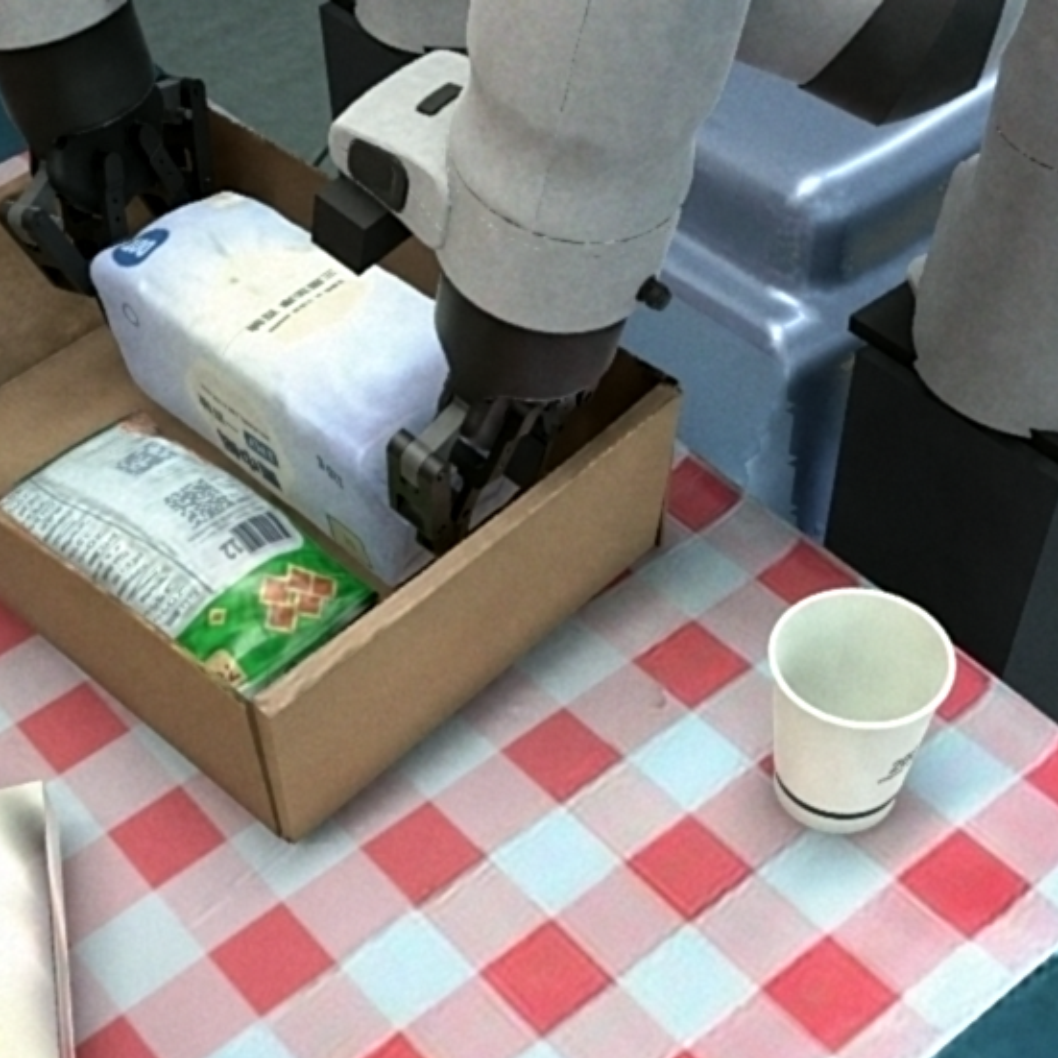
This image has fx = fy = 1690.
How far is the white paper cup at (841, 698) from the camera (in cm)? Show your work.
Real span ≈ 10.3 cm
Opposite edges: (786, 810), (894, 595)
Span in pixels = sqrt((894 - 786)^2 + (810 - 595)^2) = 241 px
Depth = focal length * real span / span in pixels = 1690 * 10.3 / 241 = 72.2 cm
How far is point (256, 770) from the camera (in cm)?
69.6
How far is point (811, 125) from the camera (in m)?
1.001
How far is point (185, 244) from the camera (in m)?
0.814
